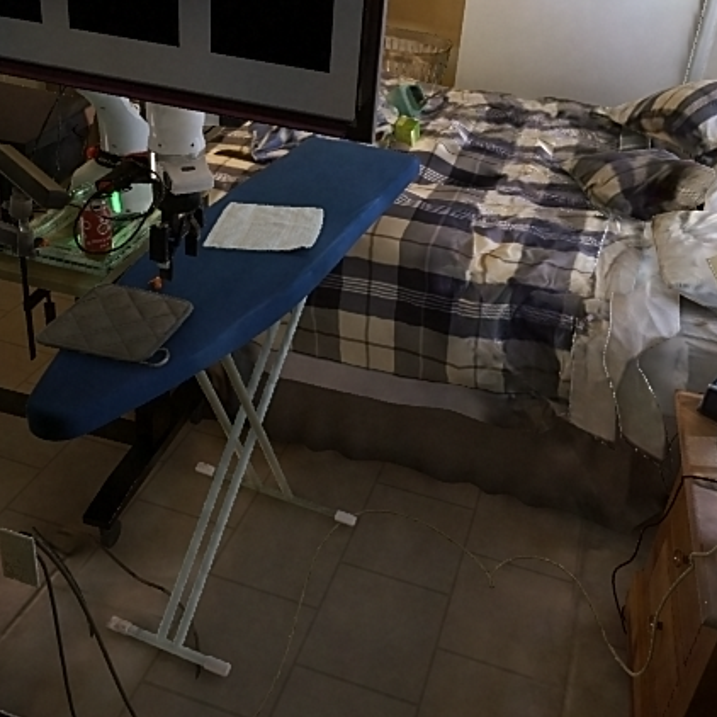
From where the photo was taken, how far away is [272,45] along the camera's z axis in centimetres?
93.1

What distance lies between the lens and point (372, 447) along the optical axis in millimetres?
2657

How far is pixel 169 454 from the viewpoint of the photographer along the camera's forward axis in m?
2.638

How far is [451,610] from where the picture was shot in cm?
225.9

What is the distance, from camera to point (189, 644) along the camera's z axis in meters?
2.128

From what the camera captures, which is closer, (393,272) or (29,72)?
(29,72)

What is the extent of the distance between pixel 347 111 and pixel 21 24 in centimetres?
42.1

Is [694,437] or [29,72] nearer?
[29,72]

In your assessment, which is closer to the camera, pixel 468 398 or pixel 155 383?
pixel 155 383

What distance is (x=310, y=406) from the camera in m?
2.631

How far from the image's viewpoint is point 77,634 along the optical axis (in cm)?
212.8

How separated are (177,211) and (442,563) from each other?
137.7cm

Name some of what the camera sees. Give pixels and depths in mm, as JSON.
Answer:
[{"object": "white towel", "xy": [298, 221], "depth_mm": 1941}, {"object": "plaid pillow", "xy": [697, 143], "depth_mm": 2752}]

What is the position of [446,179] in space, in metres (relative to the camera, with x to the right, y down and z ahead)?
(0.279, -0.568, 2.696)

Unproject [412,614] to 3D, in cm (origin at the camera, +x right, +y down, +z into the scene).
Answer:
(13.5, 62.0, 224.2)

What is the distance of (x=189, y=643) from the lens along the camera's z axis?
213.1cm

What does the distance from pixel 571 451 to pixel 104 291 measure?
140.3cm

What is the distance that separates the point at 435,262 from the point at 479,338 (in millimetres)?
236
